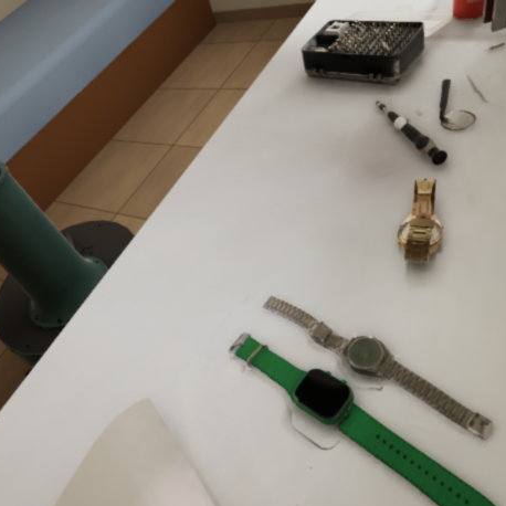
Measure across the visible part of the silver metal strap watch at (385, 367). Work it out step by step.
Physical size ≈ 22.0 cm
Edges: (279, 297), (486, 435)
Size in pixels = √((486 − 279)² + (435 − 297)²) = 249 px
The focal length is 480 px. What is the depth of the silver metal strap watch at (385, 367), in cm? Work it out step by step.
Depth = focal length × physical size ÷ size in pixels = 480 × 22.0 ÷ 249 = 42.4 cm
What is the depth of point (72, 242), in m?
1.49
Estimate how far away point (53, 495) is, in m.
0.45
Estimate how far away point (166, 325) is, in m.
0.54
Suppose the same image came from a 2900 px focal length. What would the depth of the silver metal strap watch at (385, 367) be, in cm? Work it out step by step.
Depth = focal length × physical size ÷ size in pixels = 2900 × 22.0 ÷ 249 = 256.2 cm
